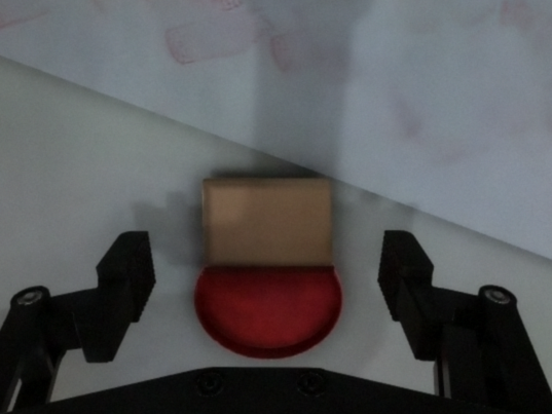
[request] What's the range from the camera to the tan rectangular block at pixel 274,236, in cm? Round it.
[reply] about 13 centimeters
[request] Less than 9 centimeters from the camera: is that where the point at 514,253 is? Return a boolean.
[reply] false
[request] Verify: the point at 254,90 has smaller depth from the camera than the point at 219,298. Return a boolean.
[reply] true
